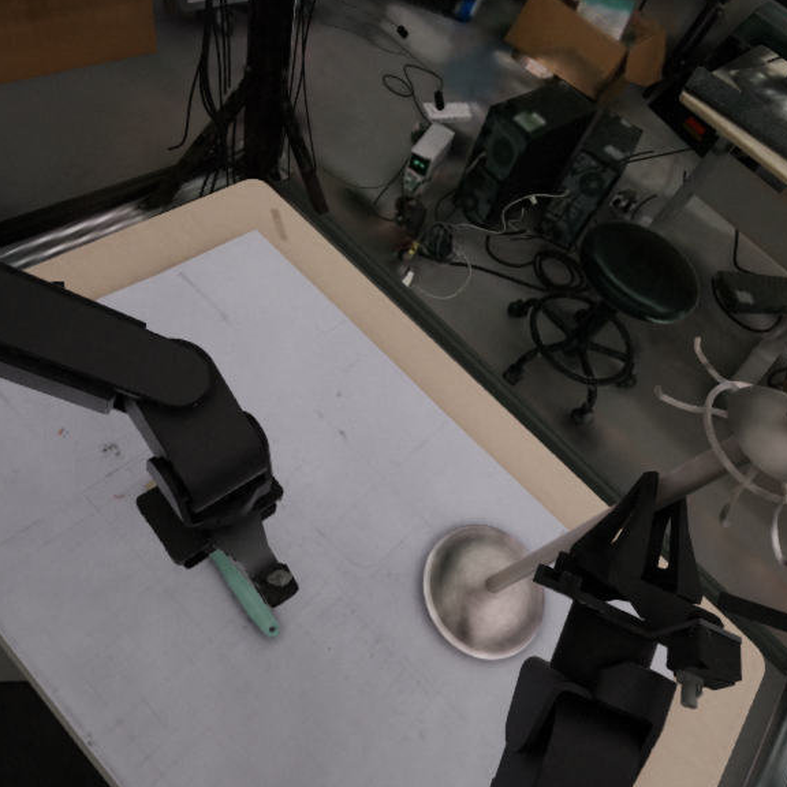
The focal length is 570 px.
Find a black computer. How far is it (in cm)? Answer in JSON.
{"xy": [504, 164], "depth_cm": 173.3}
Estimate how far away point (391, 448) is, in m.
0.711
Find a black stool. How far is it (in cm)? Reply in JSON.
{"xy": [642, 291], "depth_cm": 131.8}
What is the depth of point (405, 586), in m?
0.632
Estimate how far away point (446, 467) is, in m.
0.720
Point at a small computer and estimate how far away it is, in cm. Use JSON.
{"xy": [605, 142], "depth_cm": 179.0}
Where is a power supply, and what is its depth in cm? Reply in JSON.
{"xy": [436, 140], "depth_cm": 187.1}
